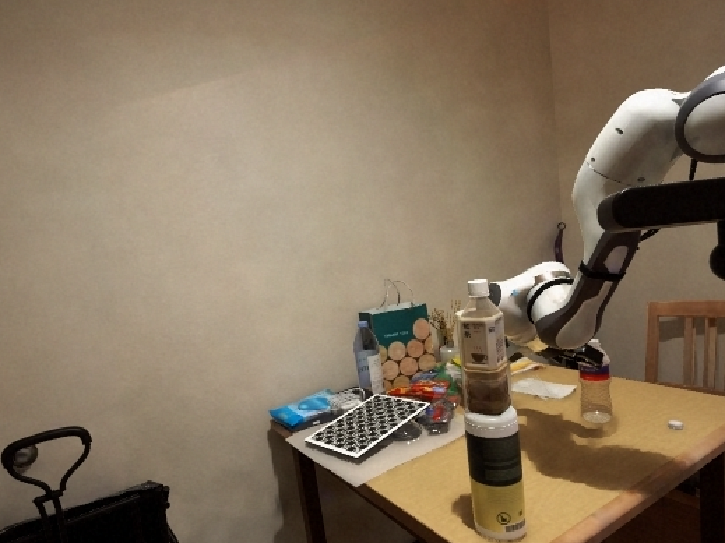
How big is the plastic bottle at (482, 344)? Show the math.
Actual size ~ 19.3 cm
Endpoints: (478, 296), (490, 415)
Size in the image = sqrt((490 - 478)**2 + (415 - 296)**2) = 120 px
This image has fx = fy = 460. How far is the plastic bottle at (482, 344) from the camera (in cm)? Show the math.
Depth = focal length * actual size / size in the image = 460 * 19.3 / 120 = 74.0 cm
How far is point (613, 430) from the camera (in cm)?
106.9
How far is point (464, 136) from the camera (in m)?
1.805
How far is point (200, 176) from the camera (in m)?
1.336
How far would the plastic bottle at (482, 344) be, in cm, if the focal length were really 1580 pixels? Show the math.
Depth = focal length * actual size / size in the image = 1580 * 19.3 / 120 = 254.1 cm
